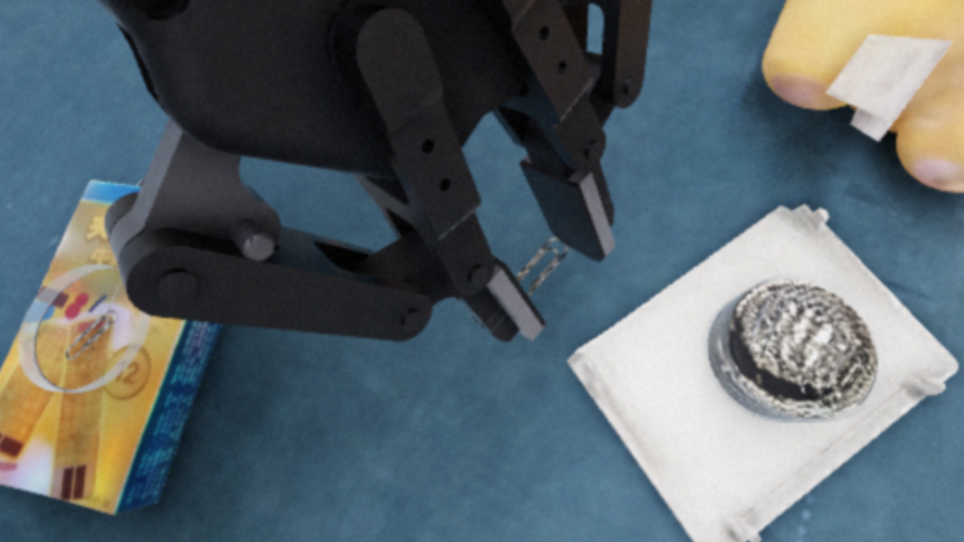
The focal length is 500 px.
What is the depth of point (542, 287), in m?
0.256
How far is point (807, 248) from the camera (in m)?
0.244
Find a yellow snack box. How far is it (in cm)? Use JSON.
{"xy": [54, 451], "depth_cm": 22.4}
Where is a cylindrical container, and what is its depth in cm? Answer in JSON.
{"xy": [713, 342], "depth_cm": 22.0}
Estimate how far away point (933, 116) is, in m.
0.214
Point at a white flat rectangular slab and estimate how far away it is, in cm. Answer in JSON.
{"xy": [658, 355], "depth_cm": 23.4}
